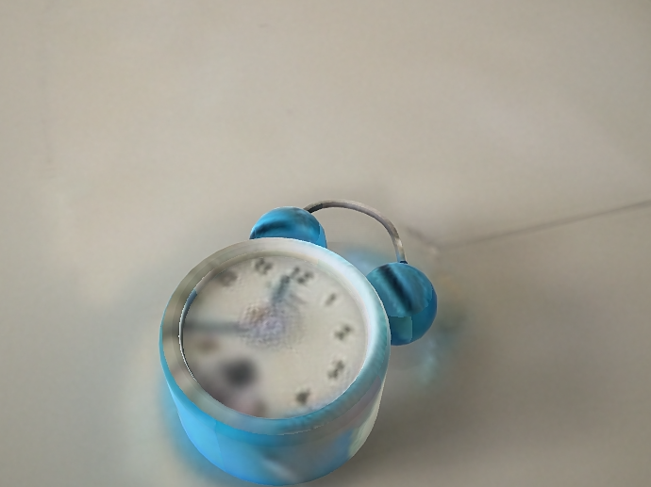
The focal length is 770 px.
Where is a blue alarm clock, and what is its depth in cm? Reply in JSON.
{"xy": [267, 315], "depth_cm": 33.9}
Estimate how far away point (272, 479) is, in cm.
32.7
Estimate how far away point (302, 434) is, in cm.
30.0
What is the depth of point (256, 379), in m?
0.319
